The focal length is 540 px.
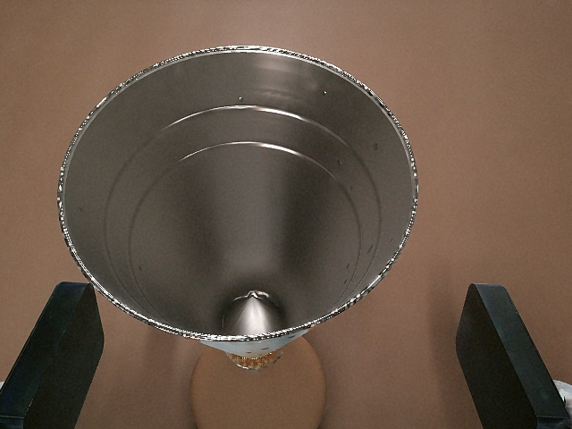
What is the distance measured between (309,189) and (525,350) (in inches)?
2.04

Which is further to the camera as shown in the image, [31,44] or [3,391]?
[31,44]

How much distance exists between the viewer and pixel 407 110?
0.769 feet

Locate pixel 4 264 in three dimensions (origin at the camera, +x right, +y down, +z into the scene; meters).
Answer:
(-0.101, 0.018, 0.191)

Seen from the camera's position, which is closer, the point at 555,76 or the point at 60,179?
the point at 60,179

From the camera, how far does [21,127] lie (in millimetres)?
225

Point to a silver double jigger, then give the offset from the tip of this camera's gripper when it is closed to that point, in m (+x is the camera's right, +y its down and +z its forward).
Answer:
(234,155), offset (-0.009, -0.027, -0.041)

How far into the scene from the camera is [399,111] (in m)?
0.23

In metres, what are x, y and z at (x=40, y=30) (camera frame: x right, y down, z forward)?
(-0.118, -0.088, 0.256)

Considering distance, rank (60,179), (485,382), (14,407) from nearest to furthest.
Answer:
(60,179) → (14,407) → (485,382)

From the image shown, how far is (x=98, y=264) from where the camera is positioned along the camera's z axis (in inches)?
2.72

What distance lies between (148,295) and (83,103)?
175mm

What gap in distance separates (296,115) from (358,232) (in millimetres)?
22

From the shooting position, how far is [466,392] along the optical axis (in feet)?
0.56

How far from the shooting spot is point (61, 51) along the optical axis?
24.9 cm

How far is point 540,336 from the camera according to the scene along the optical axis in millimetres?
182

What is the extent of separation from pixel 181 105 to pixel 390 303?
0.12 m

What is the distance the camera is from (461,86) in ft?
0.80
